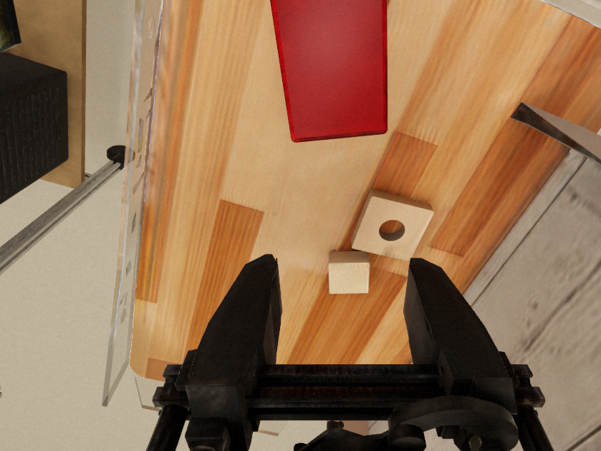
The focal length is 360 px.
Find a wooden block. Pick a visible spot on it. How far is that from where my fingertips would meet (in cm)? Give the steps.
Where the fingertips would meet: at (342, 280), depth ≈ 13.5 cm
Wooden block: at (407, 235), depth ≈ 24.5 cm
Ahead = object depth - fingertip depth = 24.5 - 13.5 = 11.0 cm
Right of the fingertips ≈ 4.8 cm
Down from the fingertips ≈ -0.5 cm
Distance = √(ahead² + right² + down²) = √(11.0² + 4.8² + (-0.5)²) = 12.0 cm
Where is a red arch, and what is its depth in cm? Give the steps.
Pixel: (319, 49)
Edge pixels: (275, 40), (387, 38)
Apparent span = √((387 - 275)² + (40 - 38)²) = 112 px
True span ≈ 3.0 cm
Depth = focal length · true span / apparent span = 360 · 3.0 / 112 = 9.6 cm
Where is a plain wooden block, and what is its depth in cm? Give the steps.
Pixel: (349, 277)
Edge pixels: (348, 251), (348, 293)
Apparent span = 293 - 251 = 42 px
True span ≈ 3.2 cm
Depth = focal length · true span / apparent span = 360 · 3.2 / 42 = 27.4 cm
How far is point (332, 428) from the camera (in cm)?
8.0
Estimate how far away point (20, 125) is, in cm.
48.7
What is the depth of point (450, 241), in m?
0.260
